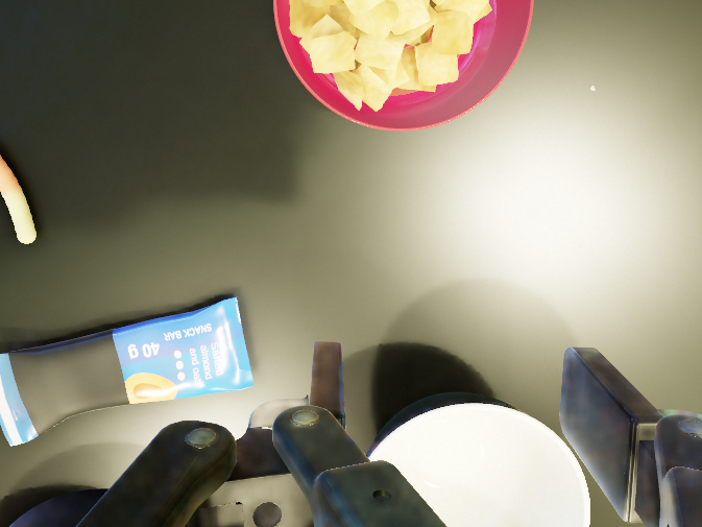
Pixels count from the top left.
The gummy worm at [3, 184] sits 0.329 m from the camera.
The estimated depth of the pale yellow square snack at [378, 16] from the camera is 0.298 m.
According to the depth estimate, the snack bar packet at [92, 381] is 0.350 m from the camera.
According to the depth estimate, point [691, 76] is 0.343 m from the camera.
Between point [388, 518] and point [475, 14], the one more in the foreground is point [388, 518].
